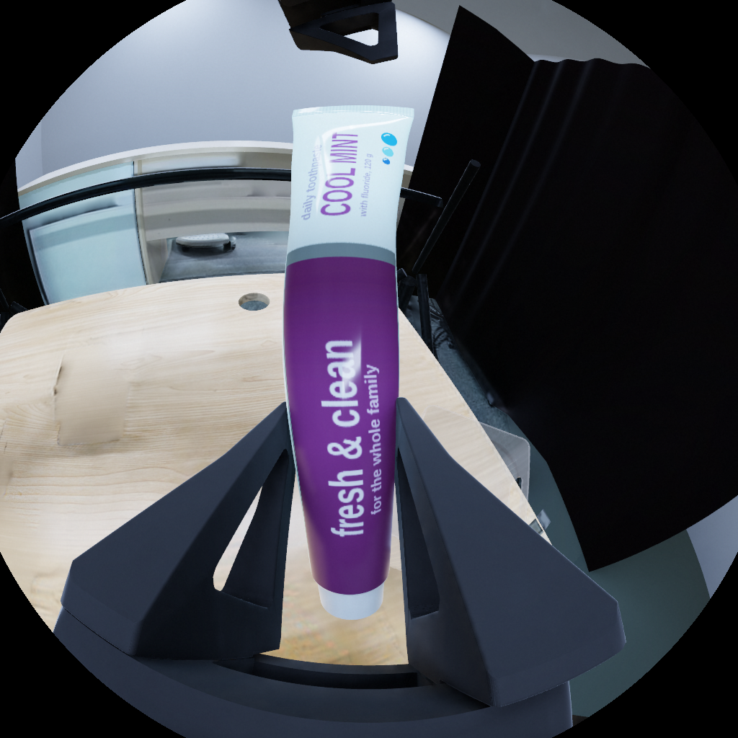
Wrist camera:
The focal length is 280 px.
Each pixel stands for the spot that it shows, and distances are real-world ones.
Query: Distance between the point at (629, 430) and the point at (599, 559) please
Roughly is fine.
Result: 22 inches
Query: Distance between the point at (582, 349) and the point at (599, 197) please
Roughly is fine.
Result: 23 inches
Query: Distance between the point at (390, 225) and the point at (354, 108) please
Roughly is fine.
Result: 2 inches
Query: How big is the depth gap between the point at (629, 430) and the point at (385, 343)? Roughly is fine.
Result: 26 inches
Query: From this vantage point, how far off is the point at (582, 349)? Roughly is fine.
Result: 35 inches
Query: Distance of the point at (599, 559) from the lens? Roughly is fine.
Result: 28 inches
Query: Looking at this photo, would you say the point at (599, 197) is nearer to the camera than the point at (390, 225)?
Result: Nope
